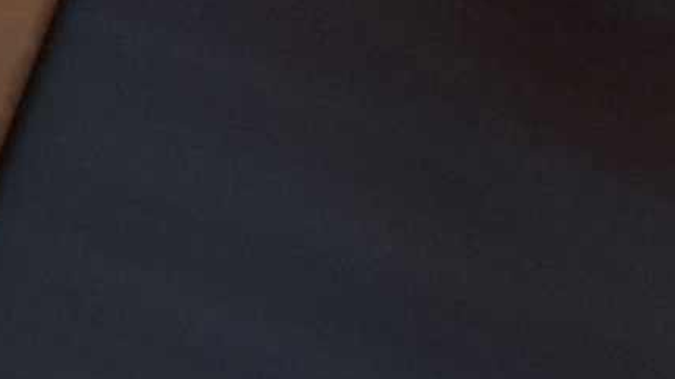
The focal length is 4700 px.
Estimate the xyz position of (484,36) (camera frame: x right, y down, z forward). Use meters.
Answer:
(0.015, -0.016, 0.493)

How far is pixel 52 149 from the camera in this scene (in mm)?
432

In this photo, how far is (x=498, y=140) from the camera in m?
0.464

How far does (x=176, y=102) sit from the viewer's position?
451 mm

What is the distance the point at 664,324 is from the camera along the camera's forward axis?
0.428m

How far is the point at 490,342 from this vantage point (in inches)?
16.30

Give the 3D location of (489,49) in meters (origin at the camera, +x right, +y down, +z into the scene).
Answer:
(0.016, -0.015, 0.489)

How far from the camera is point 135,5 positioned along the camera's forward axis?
1.558 ft

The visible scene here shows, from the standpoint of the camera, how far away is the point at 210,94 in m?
0.456

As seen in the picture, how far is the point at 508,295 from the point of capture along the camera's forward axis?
426 mm

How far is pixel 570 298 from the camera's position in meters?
0.429

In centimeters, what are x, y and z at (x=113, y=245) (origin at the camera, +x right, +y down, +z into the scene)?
(-2.0, 0.5, 41.4)
